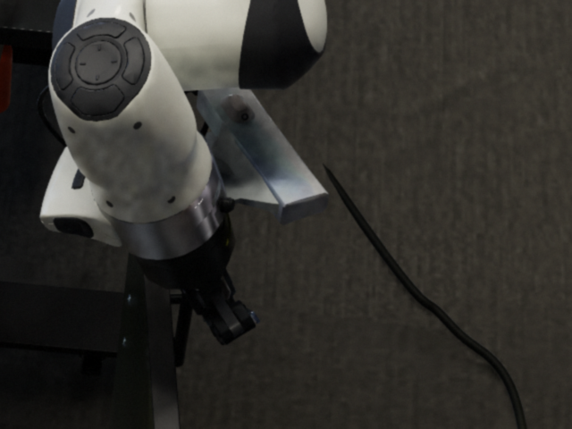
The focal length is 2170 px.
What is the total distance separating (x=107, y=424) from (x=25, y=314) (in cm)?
16.1

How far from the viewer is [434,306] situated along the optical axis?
2.640 meters

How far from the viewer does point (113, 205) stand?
58.65 inches

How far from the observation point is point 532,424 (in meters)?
2.585

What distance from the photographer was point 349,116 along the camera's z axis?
278.5cm

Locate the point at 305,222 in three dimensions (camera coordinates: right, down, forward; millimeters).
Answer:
(24, 9, 2695)

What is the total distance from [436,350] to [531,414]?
13.6cm

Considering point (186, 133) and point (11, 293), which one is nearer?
point (186, 133)

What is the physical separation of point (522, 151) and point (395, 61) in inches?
8.11

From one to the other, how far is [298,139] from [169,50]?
1.286 m

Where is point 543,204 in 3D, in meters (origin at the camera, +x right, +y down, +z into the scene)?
(0.326, -0.013, 2.751)

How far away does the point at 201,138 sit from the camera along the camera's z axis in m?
1.509

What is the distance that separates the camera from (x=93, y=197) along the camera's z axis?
1.528 metres

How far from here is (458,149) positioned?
9.117 ft

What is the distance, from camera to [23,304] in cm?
250.1

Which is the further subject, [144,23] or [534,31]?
[534,31]

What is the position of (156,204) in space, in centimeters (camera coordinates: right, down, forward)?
(-8.8, -0.7, 148.1)

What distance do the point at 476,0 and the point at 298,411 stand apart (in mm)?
671

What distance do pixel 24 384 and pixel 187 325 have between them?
28.39 inches

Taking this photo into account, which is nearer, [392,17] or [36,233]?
[36,233]

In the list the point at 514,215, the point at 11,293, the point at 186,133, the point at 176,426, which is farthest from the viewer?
the point at 514,215

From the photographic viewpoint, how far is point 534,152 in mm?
2791

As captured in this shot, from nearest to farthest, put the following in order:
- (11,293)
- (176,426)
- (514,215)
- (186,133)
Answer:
(186,133) → (176,426) → (11,293) → (514,215)
